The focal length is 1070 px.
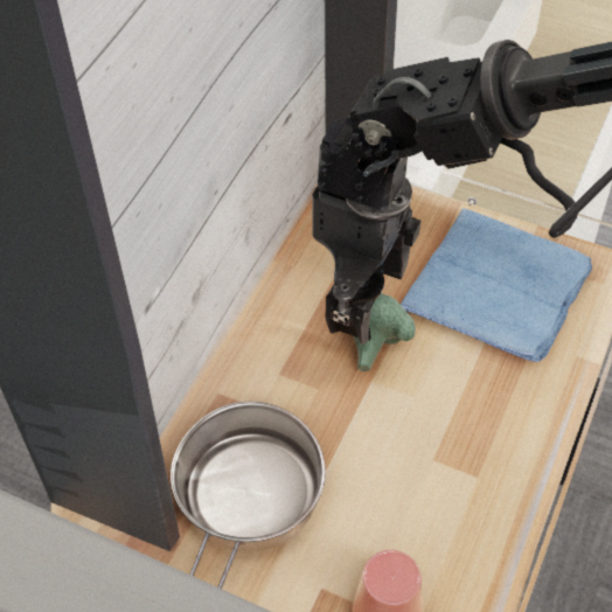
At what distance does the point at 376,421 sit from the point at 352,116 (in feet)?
0.761

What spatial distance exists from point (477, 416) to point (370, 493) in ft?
0.302

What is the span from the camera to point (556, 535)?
1.306m

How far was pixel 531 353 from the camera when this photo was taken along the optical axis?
0.732 m

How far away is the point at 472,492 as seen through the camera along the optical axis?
681 mm

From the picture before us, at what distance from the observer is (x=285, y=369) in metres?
0.739

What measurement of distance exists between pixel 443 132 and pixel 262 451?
0.273 metres

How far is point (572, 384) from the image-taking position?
0.728 m

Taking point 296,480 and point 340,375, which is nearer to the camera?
point 296,480

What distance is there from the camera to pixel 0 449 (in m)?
1.391

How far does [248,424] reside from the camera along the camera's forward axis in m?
0.699

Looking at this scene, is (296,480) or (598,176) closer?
(296,480)

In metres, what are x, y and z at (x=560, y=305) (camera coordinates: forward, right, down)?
(0.757, 0.180, 0.000)

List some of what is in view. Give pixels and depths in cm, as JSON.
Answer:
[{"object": "blue napkin", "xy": [460, 293], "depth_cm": 76.6}, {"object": "silver metal pan", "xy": [251, 484], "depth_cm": 68.5}, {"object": "red cup", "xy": [388, 582], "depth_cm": 59.0}]

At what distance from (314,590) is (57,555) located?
0.266 meters

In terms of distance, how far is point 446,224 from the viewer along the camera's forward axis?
81.6 cm

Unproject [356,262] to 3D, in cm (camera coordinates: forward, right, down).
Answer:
(64.9, 3.1, -2.7)

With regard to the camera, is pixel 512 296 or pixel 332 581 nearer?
pixel 332 581
